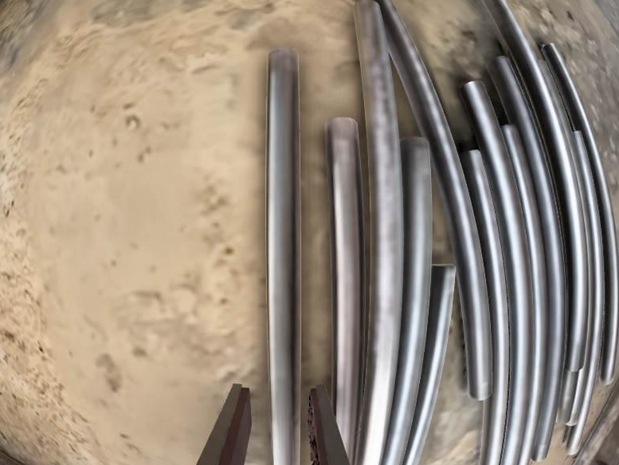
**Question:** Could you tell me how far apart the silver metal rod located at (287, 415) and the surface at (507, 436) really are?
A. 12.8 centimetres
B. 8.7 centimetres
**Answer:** A.

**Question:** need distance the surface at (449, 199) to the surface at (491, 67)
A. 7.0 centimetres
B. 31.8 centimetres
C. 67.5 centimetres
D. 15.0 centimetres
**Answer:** A.

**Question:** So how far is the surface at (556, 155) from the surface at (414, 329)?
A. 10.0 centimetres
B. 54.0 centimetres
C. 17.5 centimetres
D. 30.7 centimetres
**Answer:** A.

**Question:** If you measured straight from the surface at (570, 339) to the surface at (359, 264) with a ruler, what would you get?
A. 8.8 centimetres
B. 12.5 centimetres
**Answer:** B.

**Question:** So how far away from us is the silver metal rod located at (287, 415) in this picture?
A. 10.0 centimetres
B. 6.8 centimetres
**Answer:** A.

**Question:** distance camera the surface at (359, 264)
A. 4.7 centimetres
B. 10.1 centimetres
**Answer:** B.

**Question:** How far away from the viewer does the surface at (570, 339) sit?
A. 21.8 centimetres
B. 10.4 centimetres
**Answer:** B.

